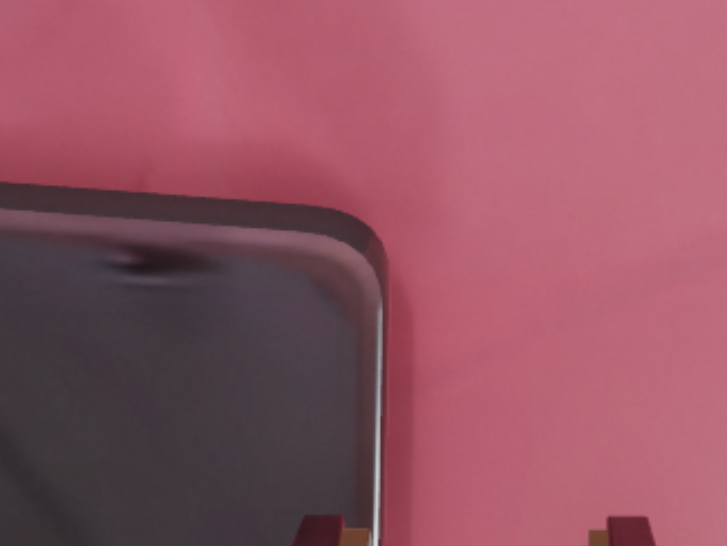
What is the depth value of the spot at pixel (352, 258), in m? Answer in JSON.
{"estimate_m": 0.229}
Need depth of the spot at pixel (90, 403) from the camera. In m, please. Answer in JSON.
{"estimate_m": 0.241}
Is the separation between the spot at pixel (260, 318) and the camera under 0.17 m? Answer in JSON.
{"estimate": false}
depth from camera for the spot at pixel (135, 540)
In m, please. Answer in JSON.
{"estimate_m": 0.249}
Along the viewing direction, how far away is the spot at pixel (318, 280), in m? Answer in JSON.
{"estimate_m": 0.231}
Quick check: how far is the spot at pixel (193, 388) from the spot at pixel (318, 280), in m? Answer in JSON.
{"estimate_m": 0.022}
